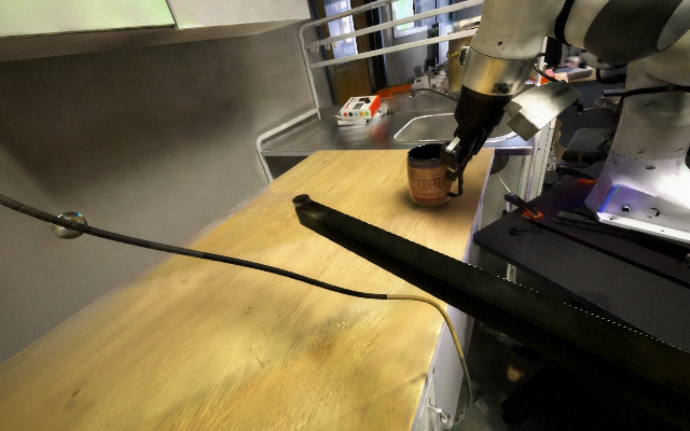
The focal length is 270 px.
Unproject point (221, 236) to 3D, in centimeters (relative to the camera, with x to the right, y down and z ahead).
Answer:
(-31.1, 5.3, 67.6)

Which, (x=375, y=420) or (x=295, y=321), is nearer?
(x=375, y=420)

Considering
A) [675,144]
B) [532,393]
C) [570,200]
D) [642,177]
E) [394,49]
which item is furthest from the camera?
[394,49]

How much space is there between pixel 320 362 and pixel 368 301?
0.111 meters

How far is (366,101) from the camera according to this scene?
1.367 meters

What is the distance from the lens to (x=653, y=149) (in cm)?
52.3

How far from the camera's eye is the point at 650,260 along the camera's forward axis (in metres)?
0.542

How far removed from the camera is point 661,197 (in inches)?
21.08

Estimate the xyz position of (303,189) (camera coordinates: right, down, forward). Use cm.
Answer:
(-12.6, -8.0, 81.6)

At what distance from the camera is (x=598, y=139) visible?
5.454ft

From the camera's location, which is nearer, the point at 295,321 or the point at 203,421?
the point at 203,421

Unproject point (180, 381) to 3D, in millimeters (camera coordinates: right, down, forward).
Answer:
(-223, 226, 364)

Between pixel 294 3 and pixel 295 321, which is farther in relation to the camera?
pixel 294 3

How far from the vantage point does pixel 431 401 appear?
0.472m

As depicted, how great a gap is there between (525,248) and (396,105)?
1.013m

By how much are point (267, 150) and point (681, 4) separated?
49.68 inches

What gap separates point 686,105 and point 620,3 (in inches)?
16.06

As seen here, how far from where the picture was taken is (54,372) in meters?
0.423

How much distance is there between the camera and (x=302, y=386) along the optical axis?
1.071 feet

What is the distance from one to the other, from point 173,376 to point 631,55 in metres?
0.689

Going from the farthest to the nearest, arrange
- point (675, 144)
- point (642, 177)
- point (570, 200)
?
point (570, 200), point (642, 177), point (675, 144)

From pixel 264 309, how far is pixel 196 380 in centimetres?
12.5

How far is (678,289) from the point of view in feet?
1.621
